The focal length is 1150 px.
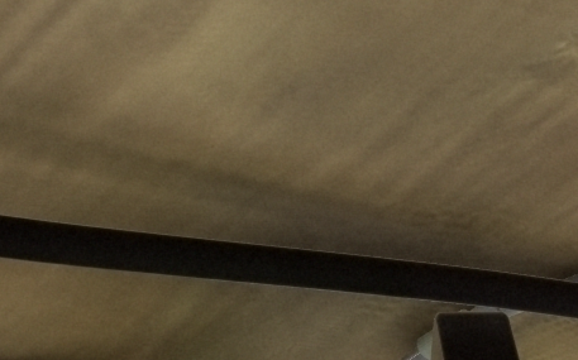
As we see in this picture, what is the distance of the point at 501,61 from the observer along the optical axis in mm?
222

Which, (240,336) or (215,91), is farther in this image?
(240,336)

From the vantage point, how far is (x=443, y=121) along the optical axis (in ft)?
0.766

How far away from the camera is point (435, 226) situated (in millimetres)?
258

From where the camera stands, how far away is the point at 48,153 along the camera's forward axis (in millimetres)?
235

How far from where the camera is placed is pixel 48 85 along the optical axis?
22.1 centimetres

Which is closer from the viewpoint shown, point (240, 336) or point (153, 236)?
point (153, 236)

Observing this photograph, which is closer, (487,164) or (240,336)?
(487,164)

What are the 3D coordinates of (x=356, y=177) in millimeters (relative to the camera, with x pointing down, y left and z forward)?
(-1, -14, 244)

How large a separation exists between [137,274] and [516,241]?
0.287ft

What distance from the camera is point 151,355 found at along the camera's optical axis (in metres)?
0.289

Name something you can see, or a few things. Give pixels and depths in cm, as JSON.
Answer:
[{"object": "black power cable", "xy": [213, 255], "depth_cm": 23.4}]

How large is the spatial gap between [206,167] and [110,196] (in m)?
0.022

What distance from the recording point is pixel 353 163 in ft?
0.792

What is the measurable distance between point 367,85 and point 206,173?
40 millimetres

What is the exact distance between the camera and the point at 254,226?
0.836ft

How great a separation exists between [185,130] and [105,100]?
0.058 feet

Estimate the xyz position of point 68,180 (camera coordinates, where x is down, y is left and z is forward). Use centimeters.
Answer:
(0.0, 4.6, 24.1)
